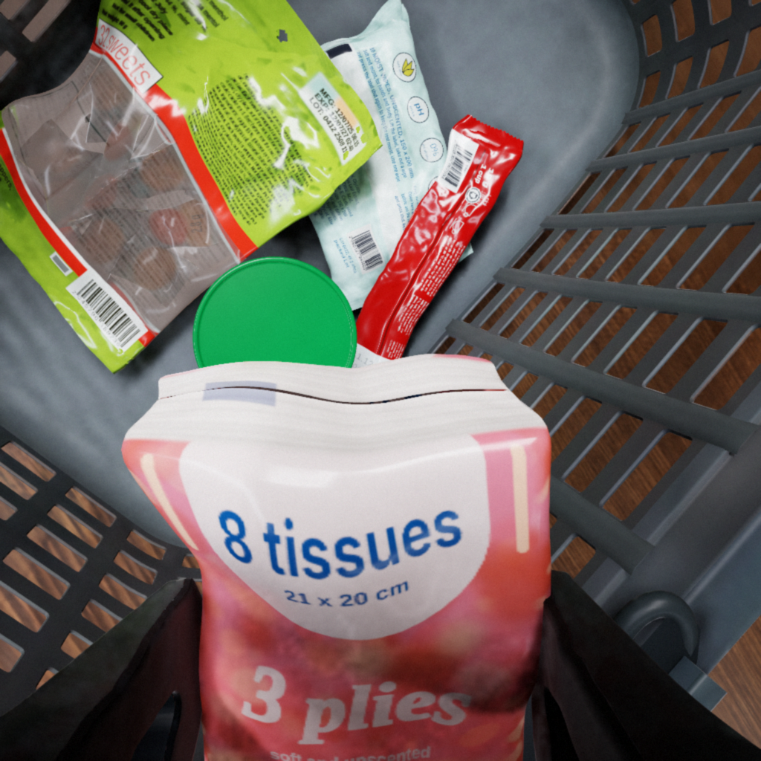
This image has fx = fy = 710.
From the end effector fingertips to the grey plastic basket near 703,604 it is 8 cm.
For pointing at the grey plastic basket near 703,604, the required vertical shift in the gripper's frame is down.
